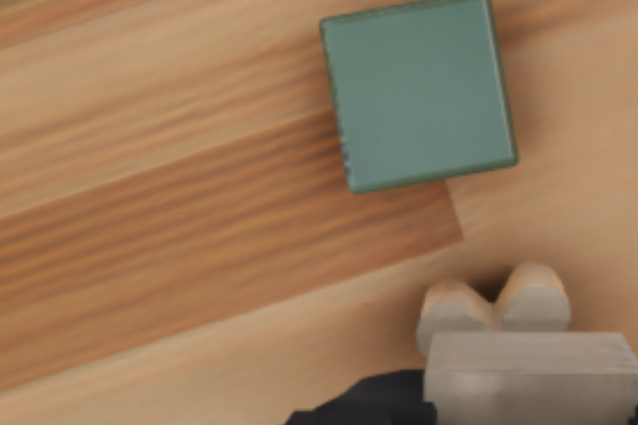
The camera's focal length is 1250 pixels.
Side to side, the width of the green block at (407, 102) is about 2.8 cm.
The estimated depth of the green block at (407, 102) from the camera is 20.4 cm.
